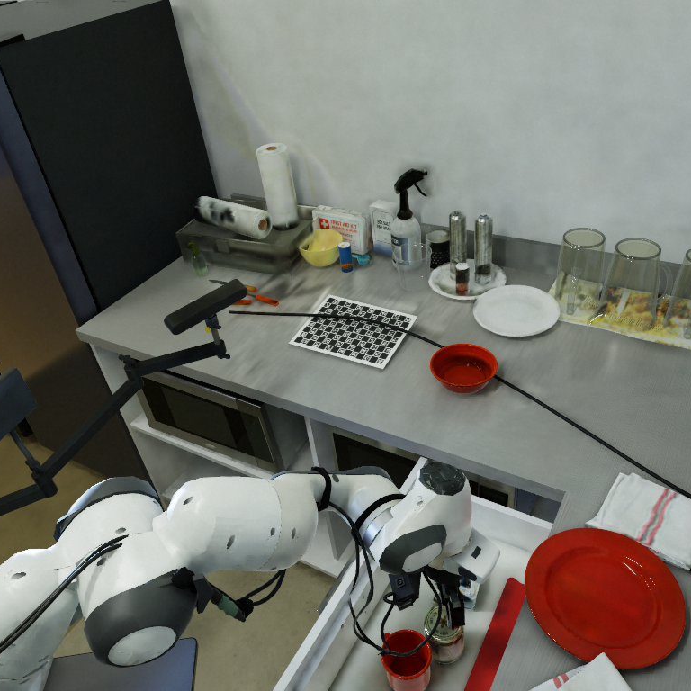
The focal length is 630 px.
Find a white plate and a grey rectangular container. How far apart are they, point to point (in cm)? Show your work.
White plate: pixel (510, 311), depth ≈ 176.5 cm
Grey rectangular container: pixel (283, 251), depth ≈ 199.1 cm
Offset in the image plane ≈ 69.5 cm
Depth offset = 199.1 - 176.5 = 22.6 cm
Distance = sqrt(offset in the image plane^2 + depth offset^2) = sqrt(69.5^2 + 22.6^2) = 73.1 cm
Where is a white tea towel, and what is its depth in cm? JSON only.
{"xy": [678, 524], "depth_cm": 115.8}
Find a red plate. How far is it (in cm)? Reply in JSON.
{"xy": [606, 605], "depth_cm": 106.9}
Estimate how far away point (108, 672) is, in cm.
118.1
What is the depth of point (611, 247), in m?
1.78
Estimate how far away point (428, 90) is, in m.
1.78
